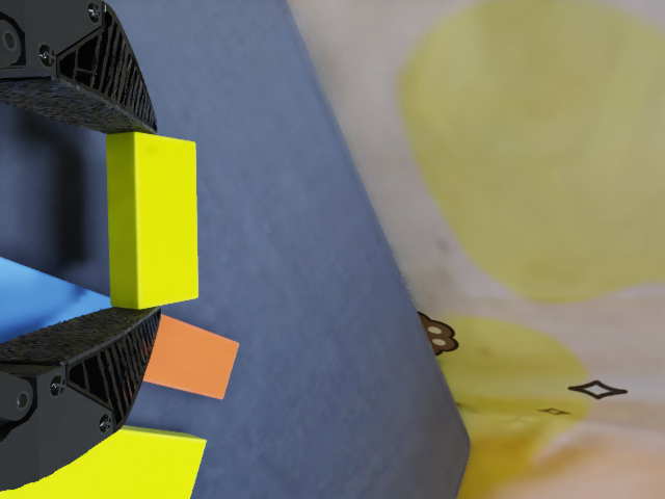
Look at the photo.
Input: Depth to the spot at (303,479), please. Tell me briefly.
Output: The estimated depth of the spot at (303,479) from the camera is 0.345 m.
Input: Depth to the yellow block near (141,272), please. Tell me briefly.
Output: The estimated depth of the yellow block near (141,272) from the camera is 0.176 m.
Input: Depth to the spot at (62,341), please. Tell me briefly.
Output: The estimated depth of the spot at (62,341) from the camera is 0.143 m.
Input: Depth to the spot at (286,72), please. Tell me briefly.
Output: The estimated depth of the spot at (286,72) from the camera is 0.314 m.
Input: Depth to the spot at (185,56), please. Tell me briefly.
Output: The estimated depth of the spot at (185,56) from the camera is 0.253 m.
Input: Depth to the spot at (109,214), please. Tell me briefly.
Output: The estimated depth of the spot at (109,214) from the camera is 0.180 m.
